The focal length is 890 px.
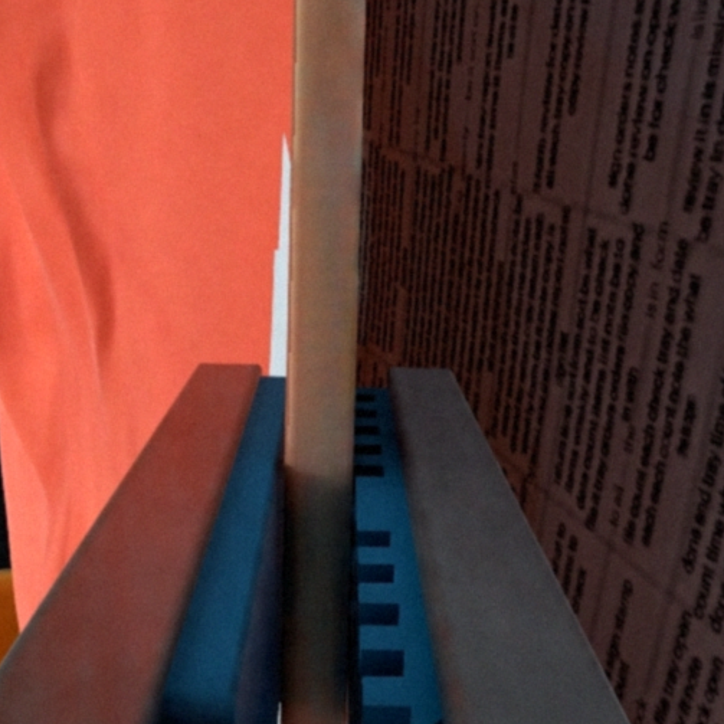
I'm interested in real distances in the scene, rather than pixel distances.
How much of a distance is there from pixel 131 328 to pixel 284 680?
1.209ft

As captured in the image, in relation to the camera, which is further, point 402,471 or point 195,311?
point 195,311

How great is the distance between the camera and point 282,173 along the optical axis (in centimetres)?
22.7

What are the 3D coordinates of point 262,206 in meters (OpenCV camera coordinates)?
(-0.027, -0.043, 0.243)

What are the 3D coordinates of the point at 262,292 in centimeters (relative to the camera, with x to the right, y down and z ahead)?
(-2.8, -1.9, 25.0)

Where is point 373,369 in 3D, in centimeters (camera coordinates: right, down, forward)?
(0.2, 0.2, 18.7)

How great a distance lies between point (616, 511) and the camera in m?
0.119

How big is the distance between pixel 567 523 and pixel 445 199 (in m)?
0.059

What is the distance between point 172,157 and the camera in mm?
325

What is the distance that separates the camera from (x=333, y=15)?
0.053 metres

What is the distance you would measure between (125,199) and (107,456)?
0.182 m

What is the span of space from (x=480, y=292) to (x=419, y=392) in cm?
7.5

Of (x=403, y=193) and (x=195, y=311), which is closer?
(x=403, y=193)

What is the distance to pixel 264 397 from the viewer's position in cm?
7.4

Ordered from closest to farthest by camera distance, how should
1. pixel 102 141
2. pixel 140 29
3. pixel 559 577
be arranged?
pixel 559 577, pixel 140 29, pixel 102 141

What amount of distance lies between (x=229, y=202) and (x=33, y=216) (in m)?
0.280

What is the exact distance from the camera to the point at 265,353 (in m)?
0.253

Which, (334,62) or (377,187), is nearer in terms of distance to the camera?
(334,62)

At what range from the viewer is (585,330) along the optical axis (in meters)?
0.122

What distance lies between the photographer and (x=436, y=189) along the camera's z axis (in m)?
0.156

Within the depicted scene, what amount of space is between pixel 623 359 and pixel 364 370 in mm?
83

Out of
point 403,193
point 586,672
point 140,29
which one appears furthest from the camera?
point 140,29

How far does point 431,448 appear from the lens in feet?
0.203
